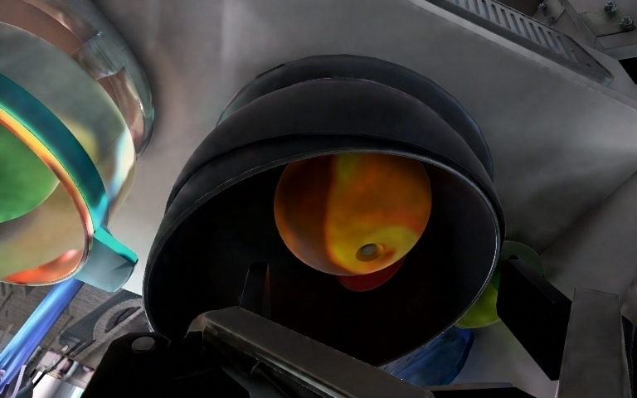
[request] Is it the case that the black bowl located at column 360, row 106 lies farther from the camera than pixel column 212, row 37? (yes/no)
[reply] No.
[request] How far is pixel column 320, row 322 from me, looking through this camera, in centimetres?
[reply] 29.7 cm.
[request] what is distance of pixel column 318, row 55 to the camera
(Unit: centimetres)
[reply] 22.4 cm.
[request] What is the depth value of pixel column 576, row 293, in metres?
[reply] 0.113 m.
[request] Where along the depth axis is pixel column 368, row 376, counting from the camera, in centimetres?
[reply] 7.5 cm.
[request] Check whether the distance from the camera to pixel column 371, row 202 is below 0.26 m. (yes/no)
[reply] Yes.
